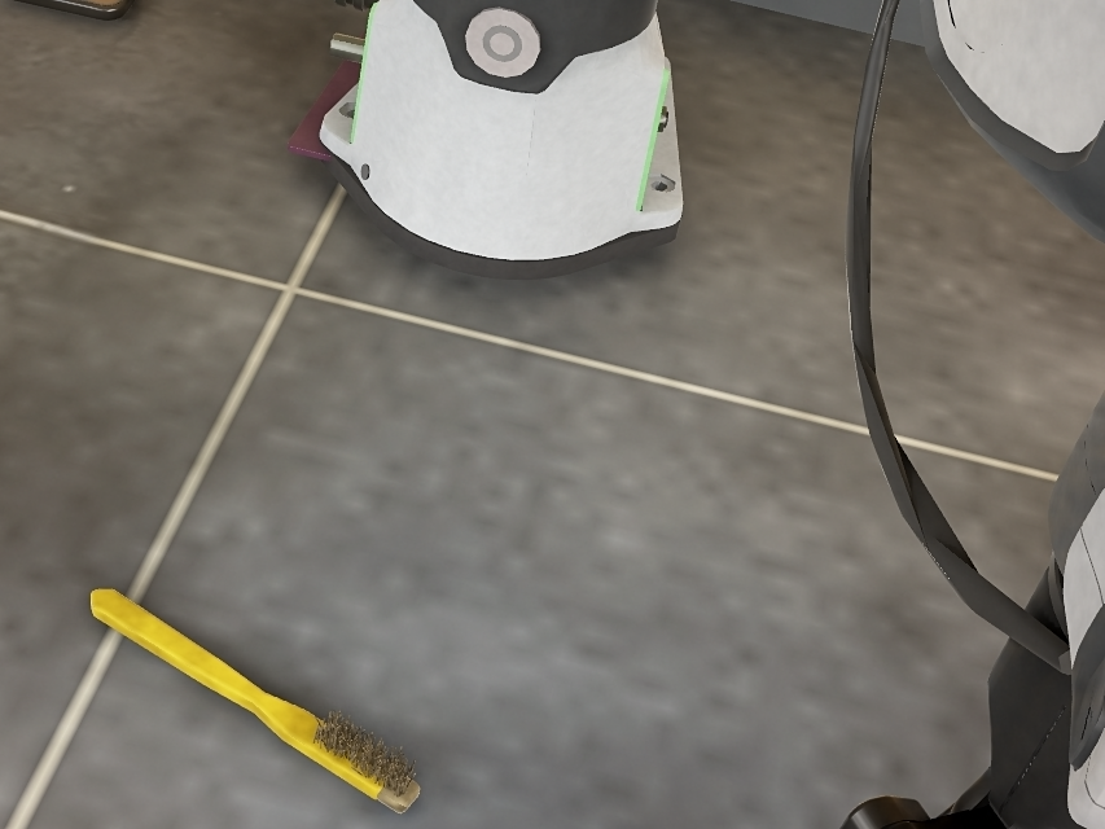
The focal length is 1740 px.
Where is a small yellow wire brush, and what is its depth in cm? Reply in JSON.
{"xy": [371, 766], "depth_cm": 63.1}
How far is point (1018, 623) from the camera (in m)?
0.39
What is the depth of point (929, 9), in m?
0.37
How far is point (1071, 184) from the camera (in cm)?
33.3
